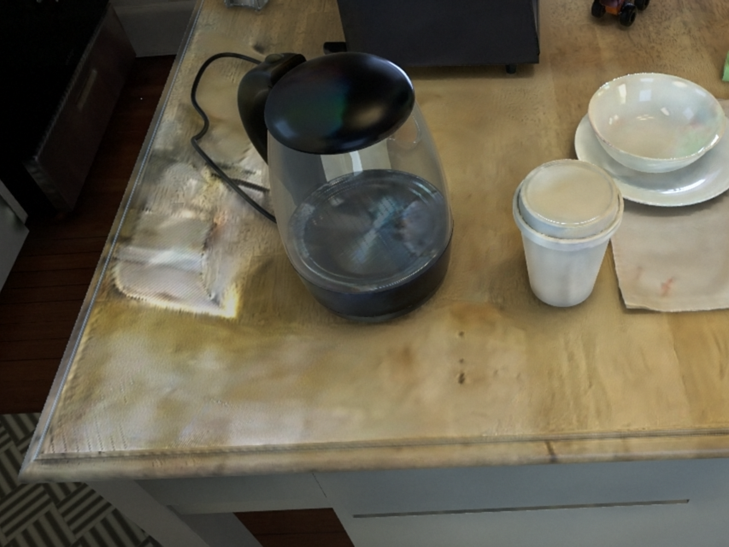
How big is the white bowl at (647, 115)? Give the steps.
Physical size: about 13.4 cm
Edge pixels: (589, 122), (725, 122)
Size in pixels = 725 - 589 = 136 px
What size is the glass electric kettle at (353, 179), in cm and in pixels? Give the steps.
Physical size: about 22.6 cm
Edge pixels: (313, 58), (398, 311)
Size in pixels = sqrt((398 - 313)^2 + (311 - 58)^2) = 267 px
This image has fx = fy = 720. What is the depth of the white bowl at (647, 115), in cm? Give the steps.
Depth = focal length * physical size / size in pixels = 720 * 13.4 / 136 = 70.9 cm
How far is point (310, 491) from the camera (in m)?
0.666
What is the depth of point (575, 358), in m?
0.620
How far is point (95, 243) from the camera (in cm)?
202.8
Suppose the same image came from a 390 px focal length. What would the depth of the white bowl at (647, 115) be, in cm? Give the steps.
Depth = focal length * physical size / size in pixels = 390 * 13.4 / 136 = 38.4 cm
